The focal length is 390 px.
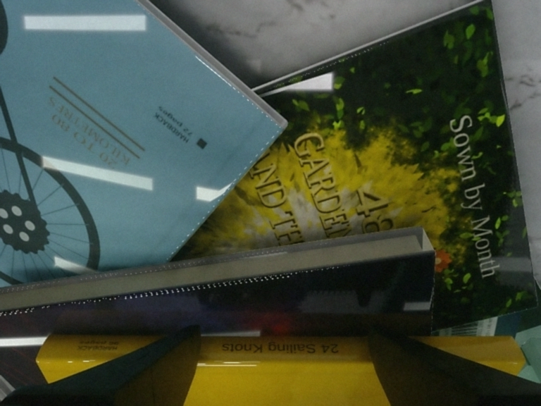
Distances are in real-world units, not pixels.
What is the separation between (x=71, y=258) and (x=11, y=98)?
7.8 centimetres

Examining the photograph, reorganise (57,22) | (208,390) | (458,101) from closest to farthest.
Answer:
(57,22) < (458,101) < (208,390)

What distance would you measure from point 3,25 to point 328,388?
201mm

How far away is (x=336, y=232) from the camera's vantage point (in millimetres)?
188

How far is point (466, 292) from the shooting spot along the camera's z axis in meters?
0.20

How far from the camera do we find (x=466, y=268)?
0.19m

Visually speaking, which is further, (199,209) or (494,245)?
(494,245)

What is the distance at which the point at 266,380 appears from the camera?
0.18 metres

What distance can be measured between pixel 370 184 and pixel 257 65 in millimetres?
74

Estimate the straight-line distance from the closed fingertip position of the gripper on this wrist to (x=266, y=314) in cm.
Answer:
1.2

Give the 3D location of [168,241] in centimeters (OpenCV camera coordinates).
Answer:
(-4.6, 1.7, 17.4)

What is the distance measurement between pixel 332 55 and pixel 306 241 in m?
0.09

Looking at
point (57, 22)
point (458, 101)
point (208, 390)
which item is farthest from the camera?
point (208, 390)

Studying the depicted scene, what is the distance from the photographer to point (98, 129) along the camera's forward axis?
0.509ft

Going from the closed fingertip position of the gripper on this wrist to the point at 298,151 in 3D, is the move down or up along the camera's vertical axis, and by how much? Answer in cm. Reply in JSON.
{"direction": "up", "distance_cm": 7.8}

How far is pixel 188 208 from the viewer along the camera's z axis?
164 mm

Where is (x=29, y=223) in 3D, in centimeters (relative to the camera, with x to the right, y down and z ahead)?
(-11.6, 1.0, 18.7)

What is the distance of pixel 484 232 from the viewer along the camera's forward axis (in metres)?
0.18

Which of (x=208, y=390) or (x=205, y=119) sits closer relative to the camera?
(x=205, y=119)

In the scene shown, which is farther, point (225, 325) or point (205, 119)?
point (225, 325)

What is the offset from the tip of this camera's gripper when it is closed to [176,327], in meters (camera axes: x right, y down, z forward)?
(-0.049, 0.002, 0.012)

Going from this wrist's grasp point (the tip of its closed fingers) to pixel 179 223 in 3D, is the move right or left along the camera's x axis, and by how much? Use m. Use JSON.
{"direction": "left", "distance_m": 0.045}

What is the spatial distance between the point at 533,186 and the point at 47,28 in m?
0.24

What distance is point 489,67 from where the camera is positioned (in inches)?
6.07

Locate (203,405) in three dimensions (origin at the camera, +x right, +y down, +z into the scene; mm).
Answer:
(-32, 99, 189)

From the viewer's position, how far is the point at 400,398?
13.3 cm

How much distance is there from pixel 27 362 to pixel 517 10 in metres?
0.28
